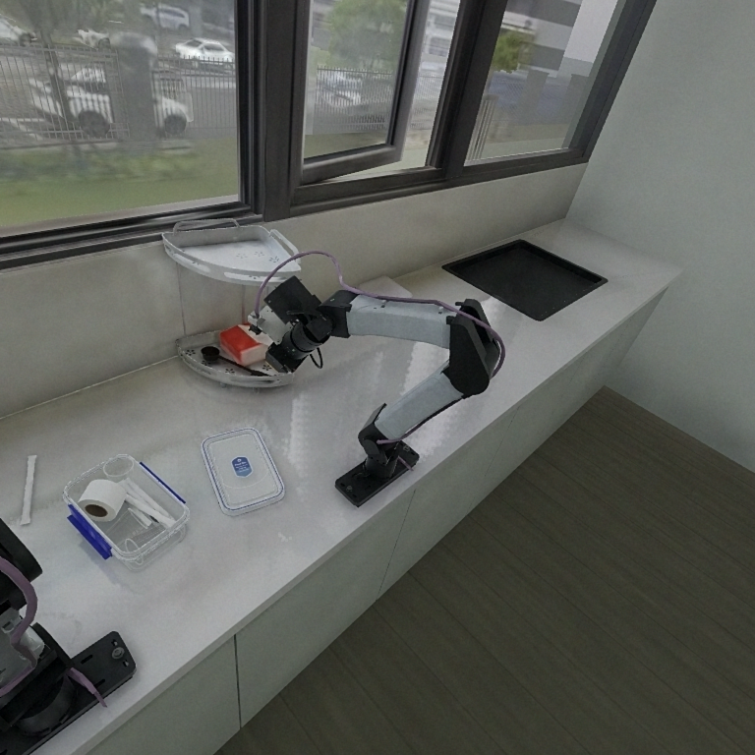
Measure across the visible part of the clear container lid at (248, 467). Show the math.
True size ≈ 12.5 cm
Edges: (210, 480), (272, 460)
Size in pixels = √((272 - 210)² + (480 - 460)²) = 65 px
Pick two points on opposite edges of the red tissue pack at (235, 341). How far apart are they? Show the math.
True size ≈ 12.2 cm
Edges: (221, 332), (261, 360)
Size in pixels = √((261 - 221)² + (360 - 332)²) = 49 px
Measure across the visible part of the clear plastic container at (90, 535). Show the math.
True size ≈ 20.4 cm
Edges: (89, 469), (165, 552)
Size in pixels = √((165 - 89)² + (552 - 469)²) = 113 px
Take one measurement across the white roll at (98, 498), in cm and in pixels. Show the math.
True size ≈ 6.4 cm
Edges: (85, 490), (119, 510)
Size in pixels = √((119 - 85)² + (510 - 490)²) = 39 px
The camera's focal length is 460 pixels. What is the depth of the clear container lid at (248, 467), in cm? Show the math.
Depth = focal length · true size / size in pixels = 460 · 12.5 / 65 = 88.5 cm
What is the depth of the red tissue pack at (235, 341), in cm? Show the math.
Depth = focal length · true size / size in pixels = 460 · 12.2 / 49 = 114.5 cm
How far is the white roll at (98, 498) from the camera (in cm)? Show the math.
Depth = focal length · true size / size in pixels = 460 · 6.4 / 39 = 75.5 cm
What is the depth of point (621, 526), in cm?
202.5
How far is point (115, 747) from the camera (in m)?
0.740
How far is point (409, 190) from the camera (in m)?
1.509
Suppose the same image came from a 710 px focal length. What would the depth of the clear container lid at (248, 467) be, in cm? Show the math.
Depth = focal length · true size / size in pixels = 710 · 12.5 / 65 = 136.5 cm
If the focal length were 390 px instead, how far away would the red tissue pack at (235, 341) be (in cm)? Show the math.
Depth = focal length · true size / size in pixels = 390 · 12.2 / 49 = 97.1 cm
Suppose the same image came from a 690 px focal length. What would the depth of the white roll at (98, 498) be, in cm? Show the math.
Depth = focal length · true size / size in pixels = 690 · 6.4 / 39 = 113.2 cm
